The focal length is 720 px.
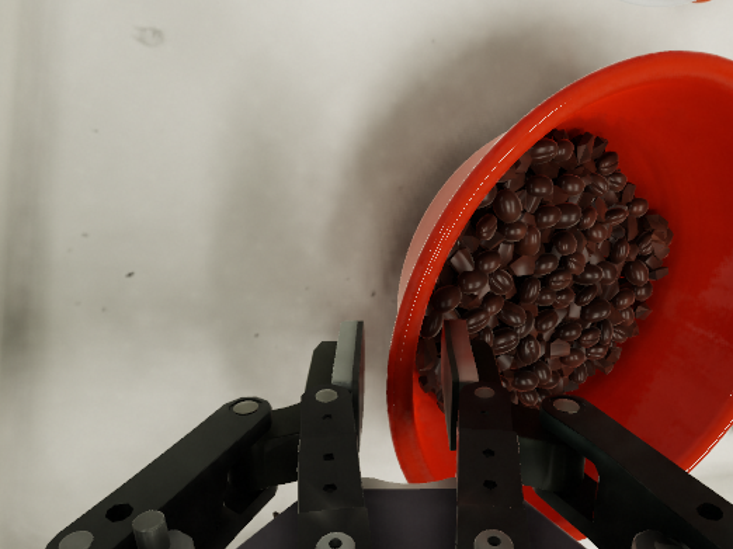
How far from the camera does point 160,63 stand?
186mm

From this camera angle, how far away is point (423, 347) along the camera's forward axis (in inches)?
8.95

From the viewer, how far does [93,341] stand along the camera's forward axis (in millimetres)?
204

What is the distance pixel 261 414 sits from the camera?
16.3 centimetres

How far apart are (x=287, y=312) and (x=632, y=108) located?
12.5 centimetres

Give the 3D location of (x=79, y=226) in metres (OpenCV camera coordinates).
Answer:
(-0.075, -0.012, 0.191)

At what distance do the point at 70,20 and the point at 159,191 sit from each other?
4.6cm

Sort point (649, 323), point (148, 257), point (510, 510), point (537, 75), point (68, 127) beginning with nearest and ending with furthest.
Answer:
point (510, 510) < point (68, 127) < point (148, 257) < point (537, 75) < point (649, 323)

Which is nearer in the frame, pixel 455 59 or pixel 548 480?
pixel 548 480

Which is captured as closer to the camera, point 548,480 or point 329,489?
point 329,489

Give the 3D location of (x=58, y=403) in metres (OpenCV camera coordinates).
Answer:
(-0.088, 0.037, 0.206)

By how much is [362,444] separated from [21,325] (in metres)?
0.12

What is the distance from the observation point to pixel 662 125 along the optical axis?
23.1 cm

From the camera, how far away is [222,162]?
0.662 feet

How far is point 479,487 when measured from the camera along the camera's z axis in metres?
0.13

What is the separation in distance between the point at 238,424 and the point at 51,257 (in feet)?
0.24

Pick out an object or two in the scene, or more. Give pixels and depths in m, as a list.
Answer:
- beans (545, 261): 0.236 m

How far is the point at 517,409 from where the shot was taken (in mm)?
172
